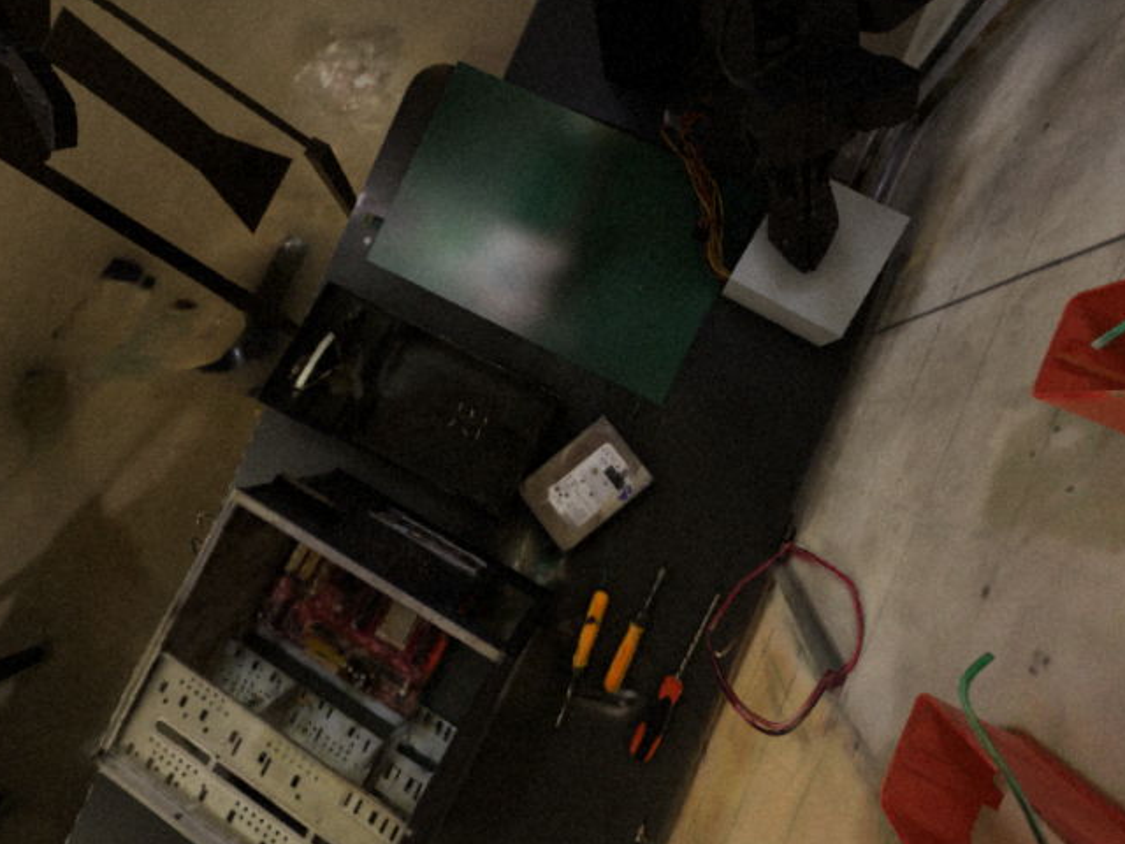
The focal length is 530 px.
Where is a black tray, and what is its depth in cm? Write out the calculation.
Pixel: (361, 401)
Edge pixels: (292, 339), (530, 458)
Span in the image = sqrt((530 - 292)**2 + (458 - 339)**2) = 266 px
Real span ~ 33.7 cm
Depth = focal length * real span / span in the image = 530 * 33.7 / 266 = 67.1 cm
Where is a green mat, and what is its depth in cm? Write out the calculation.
Pixel: (461, 222)
Edge pixels: (413, 159), (711, 301)
Span in the image = sqrt((711 - 413)**2 + (301 - 159)**2) = 330 px
Real span ~ 44.6 cm
Depth = focal length * real span / span in the image = 530 * 44.6 / 330 = 71.6 cm
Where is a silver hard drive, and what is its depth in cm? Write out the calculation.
Pixel: (561, 502)
Edge pixels: (539, 520), (629, 447)
Span in the image = sqrt((629 - 539)**2 + (520 - 447)**2) = 116 px
Real span ~ 13.9 cm
Depth = focal length * real span / span in the image = 530 * 13.9 / 116 = 63.5 cm
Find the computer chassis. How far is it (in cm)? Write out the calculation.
Pixel: (338, 554)
Edge pixels: (169, 606), (467, 771)
Span in the image = sqrt((467 - 169)**2 + (771 - 606)**2) = 341 px
Real span ~ 34.0 cm
Depth = focal length * real span / span in the image = 530 * 34.0 / 341 = 52.8 cm
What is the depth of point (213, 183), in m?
0.946
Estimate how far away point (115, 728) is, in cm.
53.0
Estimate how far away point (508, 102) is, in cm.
71.6
